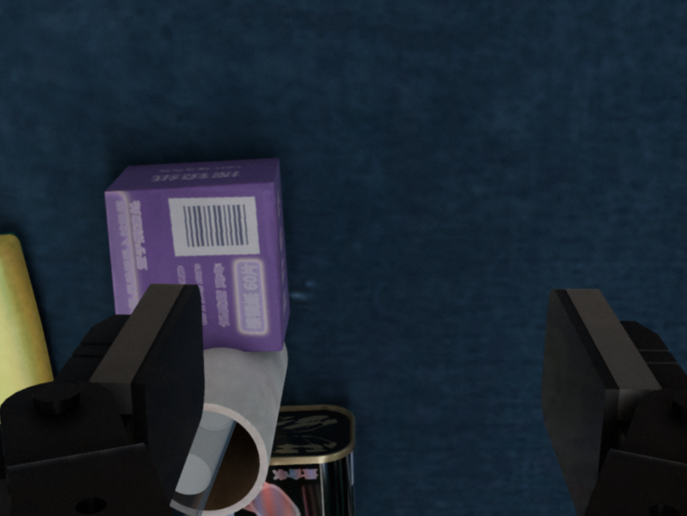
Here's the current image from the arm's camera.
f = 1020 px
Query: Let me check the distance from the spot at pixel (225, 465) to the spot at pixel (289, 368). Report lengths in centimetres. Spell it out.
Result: Seven centimetres.
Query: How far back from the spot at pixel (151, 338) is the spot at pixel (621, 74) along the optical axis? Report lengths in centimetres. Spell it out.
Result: Thirty centimetres.
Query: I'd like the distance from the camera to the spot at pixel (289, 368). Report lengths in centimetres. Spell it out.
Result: Forty-seven centimetres.
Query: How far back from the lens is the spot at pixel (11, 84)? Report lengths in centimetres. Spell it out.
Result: Forty-three centimetres.
